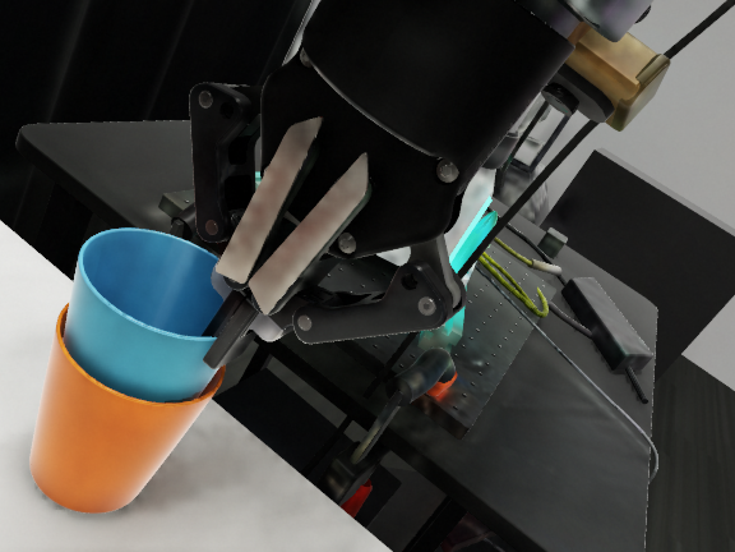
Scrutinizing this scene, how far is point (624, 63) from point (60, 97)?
1.302 m

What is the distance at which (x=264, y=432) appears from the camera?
124.4 centimetres

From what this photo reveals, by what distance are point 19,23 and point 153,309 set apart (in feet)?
3.400

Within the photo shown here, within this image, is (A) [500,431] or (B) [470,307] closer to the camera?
(A) [500,431]

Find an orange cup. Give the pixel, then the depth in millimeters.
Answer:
[106,435], 278 millimeters

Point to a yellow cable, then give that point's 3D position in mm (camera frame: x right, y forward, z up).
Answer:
[517, 295], at (168, 772, -22)

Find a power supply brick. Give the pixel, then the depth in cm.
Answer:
(610,344), 80.2 cm

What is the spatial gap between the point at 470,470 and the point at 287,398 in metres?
0.917

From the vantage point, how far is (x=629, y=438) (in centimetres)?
66.1

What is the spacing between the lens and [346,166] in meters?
0.231

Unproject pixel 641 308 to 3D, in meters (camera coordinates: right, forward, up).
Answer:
(0.426, 1.085, -0.051)

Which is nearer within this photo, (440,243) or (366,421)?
(440,243)

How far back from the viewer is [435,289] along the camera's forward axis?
0.224 metres

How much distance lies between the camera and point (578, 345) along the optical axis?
2.638 ft

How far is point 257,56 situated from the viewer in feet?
5.692

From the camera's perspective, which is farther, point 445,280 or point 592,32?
point 592,32

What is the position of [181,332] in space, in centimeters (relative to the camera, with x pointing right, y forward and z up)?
(-9.2, 33.3, -2.8)

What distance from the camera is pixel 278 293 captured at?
24.2 centimetres

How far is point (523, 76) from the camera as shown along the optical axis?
0.198m

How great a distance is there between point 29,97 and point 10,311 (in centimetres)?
97.1
